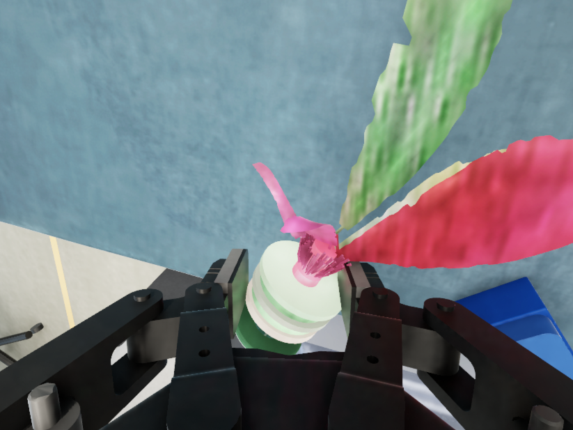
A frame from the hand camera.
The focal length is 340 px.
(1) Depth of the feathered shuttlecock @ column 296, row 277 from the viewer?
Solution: 14.5 cm
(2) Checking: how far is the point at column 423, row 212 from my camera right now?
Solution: 11.4 cm
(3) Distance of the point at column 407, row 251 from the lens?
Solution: 12.3 cm
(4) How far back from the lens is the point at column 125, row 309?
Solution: 10.2 cm
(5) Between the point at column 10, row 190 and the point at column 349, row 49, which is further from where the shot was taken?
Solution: the point at column 10, row 190
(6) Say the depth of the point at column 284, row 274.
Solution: 14.4 cm
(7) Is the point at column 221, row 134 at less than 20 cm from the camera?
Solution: no
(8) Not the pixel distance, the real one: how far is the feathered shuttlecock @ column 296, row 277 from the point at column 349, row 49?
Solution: 17.9 cm
